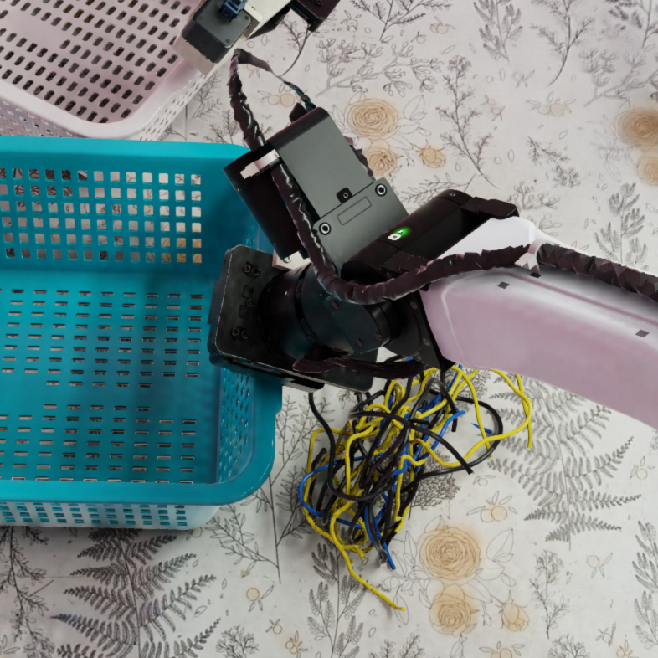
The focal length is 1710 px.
Distance to point (41, 270) exceeds distance to the black cable at (369, 477) by how much?
[1] 15.4 centimetres
[2] 57.6 centimetres
[3] 29.7 centimetres
[4] 111.7 centimetres

[1]

Tell me whether point (449, 495) is closer to the camera than point (191, 7).
[1] No
[2] Yes

[2]

What's the spatial distance between point (626, 189) and the black cable at (369, 477)?
[1] 87.5 centimetres
[2] 137.9 centimetres
[3] 55.5 centimetres
[4] 35.2 centimetres

[4]

